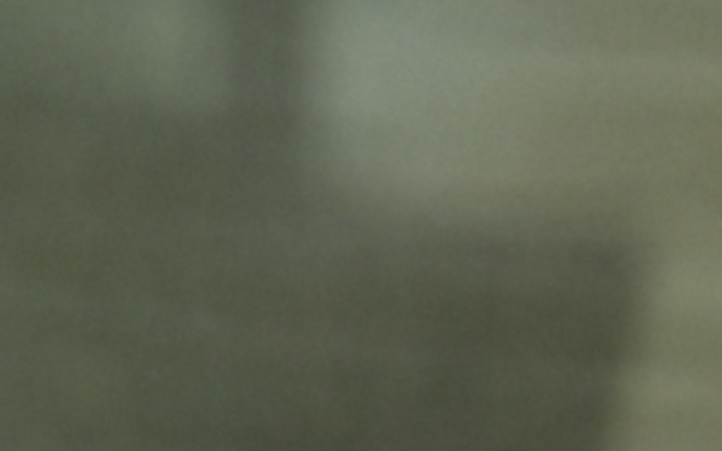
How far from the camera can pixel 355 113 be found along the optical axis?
0.354 ft

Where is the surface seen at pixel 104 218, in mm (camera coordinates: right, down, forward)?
(-36, -1, 111)

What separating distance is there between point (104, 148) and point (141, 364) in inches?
1.33

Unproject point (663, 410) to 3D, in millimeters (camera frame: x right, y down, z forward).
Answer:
(47, 29, 128)

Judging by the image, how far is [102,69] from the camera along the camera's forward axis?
104 mm

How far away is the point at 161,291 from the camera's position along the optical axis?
0.380 ft

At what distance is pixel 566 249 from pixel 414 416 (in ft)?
0.115

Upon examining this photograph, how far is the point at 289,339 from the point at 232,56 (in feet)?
0.139

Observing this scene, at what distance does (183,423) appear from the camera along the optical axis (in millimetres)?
124

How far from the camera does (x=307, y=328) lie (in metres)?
0.119

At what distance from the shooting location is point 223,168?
110 millimetres

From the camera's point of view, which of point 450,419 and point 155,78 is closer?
point 155,78

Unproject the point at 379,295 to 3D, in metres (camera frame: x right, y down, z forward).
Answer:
(0.003, 0.010, 0.118)

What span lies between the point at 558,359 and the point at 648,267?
19 mm

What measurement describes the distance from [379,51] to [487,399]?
5.6 cm

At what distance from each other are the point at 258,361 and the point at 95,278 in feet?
0.088

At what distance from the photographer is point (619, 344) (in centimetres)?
12.3

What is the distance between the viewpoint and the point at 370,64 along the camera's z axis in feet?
0.347

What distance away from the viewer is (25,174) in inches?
4.27
